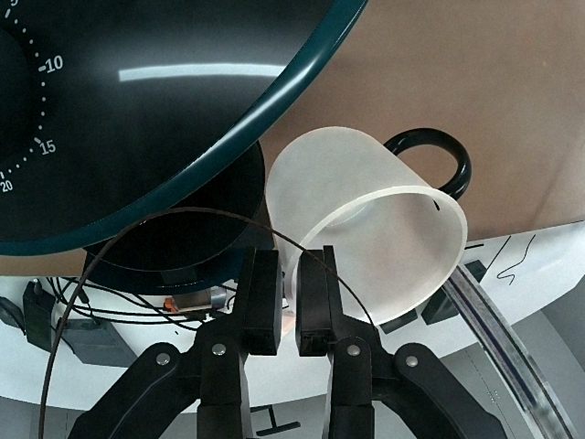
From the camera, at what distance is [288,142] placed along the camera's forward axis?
13.85 inches

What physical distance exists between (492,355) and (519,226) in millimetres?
452

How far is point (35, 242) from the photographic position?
6.7 cm

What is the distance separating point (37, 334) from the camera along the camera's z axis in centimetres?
40.8

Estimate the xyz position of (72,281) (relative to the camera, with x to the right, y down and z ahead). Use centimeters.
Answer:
(-37.3, 10.5, 39.7)

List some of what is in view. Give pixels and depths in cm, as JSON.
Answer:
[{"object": "big adapter", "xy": [46, 310], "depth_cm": 37.9}, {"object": "white cup", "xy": [348, 186], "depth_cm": 11.8}]

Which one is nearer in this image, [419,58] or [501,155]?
[419,58]

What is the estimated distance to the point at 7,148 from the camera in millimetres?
43

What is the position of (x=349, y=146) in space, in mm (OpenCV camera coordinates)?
(29, -37, 144)

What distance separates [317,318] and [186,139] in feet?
0.24

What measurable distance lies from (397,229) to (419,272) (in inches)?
1.41

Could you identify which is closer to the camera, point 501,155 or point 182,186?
point 182,186

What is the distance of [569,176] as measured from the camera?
580 millimetres

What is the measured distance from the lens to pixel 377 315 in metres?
0.17

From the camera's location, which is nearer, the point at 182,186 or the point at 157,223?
the point at 182,186

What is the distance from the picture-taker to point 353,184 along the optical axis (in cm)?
11.7

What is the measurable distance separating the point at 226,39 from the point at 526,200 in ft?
2.59

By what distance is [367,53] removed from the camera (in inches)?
11.91
